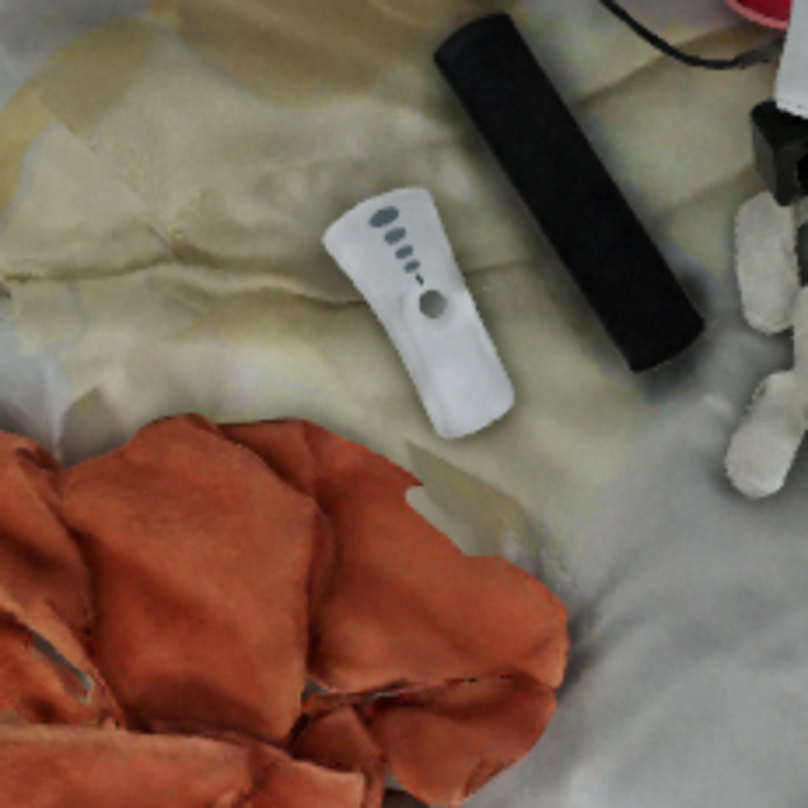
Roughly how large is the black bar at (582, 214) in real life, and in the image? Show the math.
Physical size: about 21.4 cm
Opposite edges: (461, 24), (674, 358)
Size in pixels = sqrt((674 - 461)^2 + (358 - 24)^2) = 396 px
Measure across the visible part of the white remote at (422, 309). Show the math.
Physical size: about 13.3 cm
Opposite edges: (367, 199), (480, 426)
Size in pixels = sqrt((480 - 367)^2 + (426 - 199)^2) = 254 px
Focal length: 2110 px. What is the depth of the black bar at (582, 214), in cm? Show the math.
Distance = focal length * physical size / size in pixels = 2110 * 21.4 / 396 = 114.0 cm
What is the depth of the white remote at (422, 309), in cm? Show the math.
Distance = focal length * physical size / size in pixels = 2110 * 13.3 / 254 = 110.5 cm
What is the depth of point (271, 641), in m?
1.07
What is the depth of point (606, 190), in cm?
114.8
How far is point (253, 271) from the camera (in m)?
1.12
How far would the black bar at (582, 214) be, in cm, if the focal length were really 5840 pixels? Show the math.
Distance = focal length * physical size / size in pixels = 5840 * 21.4 / 396 = 315.6 cm
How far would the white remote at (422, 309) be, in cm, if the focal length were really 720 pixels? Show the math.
Distance = focal length * physical size / size in pixels = 720 * 13.3 / 254 = 37.7 cm
